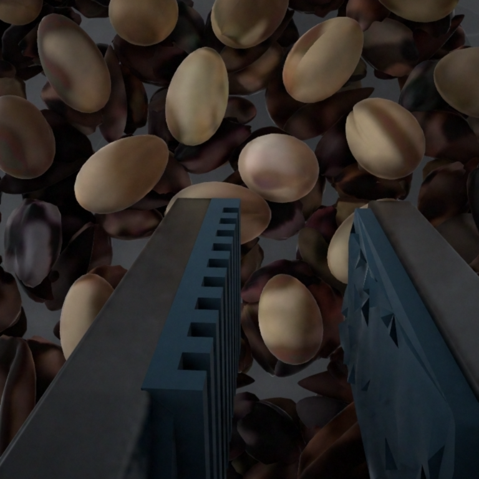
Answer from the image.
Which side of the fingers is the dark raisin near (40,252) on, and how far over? Just about 4.7 centimeters left.
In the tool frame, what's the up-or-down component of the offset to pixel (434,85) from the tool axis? Nudge it 2.3 centimeters up.
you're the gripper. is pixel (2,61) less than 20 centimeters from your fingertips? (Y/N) Y
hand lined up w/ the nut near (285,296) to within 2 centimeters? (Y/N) Y
